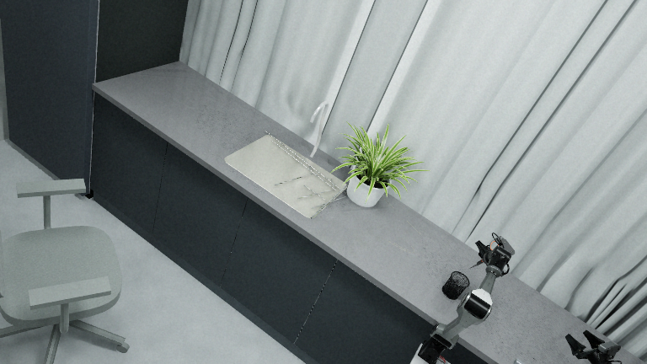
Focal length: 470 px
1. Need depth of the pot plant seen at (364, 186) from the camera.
About 2.34 m.
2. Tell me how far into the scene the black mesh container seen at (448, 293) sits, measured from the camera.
About 2.10 m.
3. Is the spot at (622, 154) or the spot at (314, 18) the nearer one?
The spot at (622, 154).
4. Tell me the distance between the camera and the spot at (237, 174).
About 2.29 m.
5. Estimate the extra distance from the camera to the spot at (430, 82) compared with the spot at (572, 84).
About 0.30 m.
